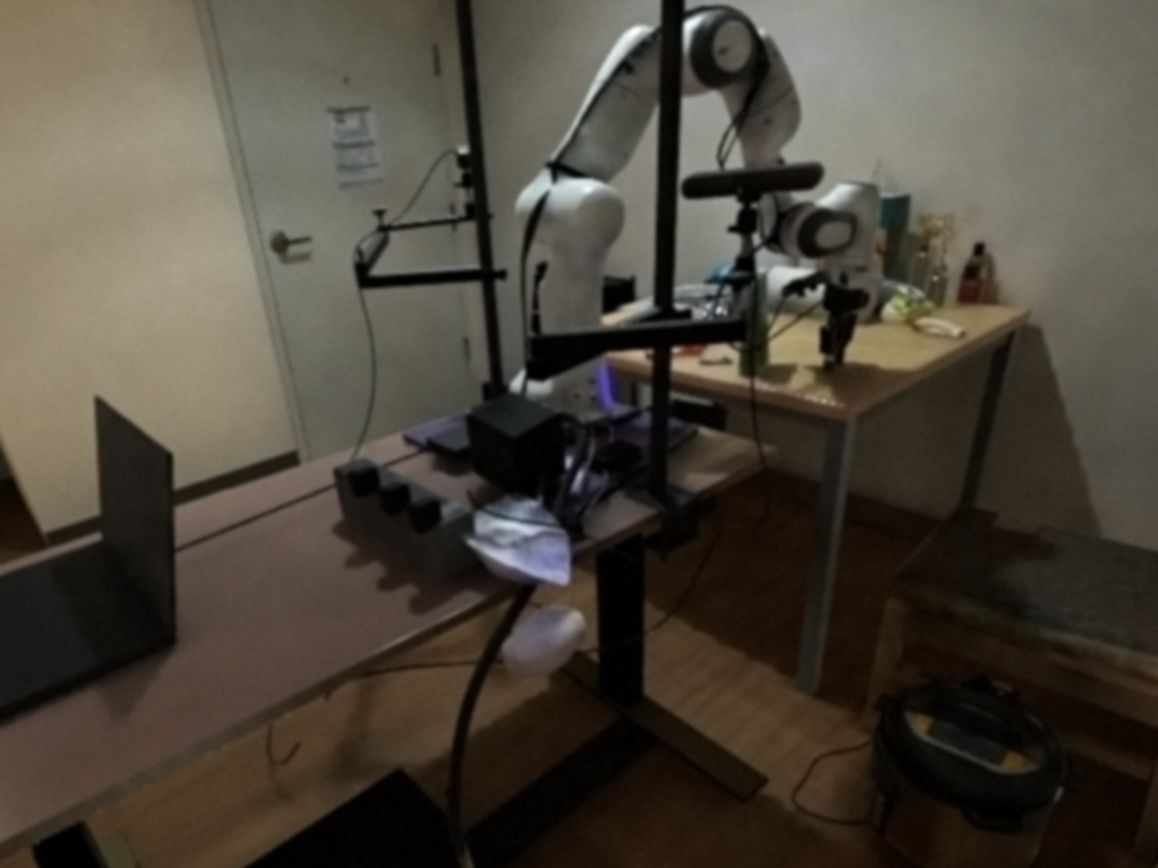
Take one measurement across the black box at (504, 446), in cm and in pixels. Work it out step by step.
Real size ≈ 14.9 cm
Endpoints: (471, 452), (563, 436)
Size in pixels = √((563 - 471)² + (452 - 436)²) = 93 px
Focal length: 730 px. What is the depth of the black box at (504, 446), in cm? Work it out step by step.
Depth = focal length × real size / size in pixels = 730 × 14.9 / 93 = 117.0 cm
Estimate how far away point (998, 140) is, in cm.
177.4
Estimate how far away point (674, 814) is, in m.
1.465
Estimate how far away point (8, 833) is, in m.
0.633
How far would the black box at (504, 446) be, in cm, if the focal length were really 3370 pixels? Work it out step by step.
Depth = focal length × real size / size in pixels = 3370 × 14.9 / 93 = 539.9 cm
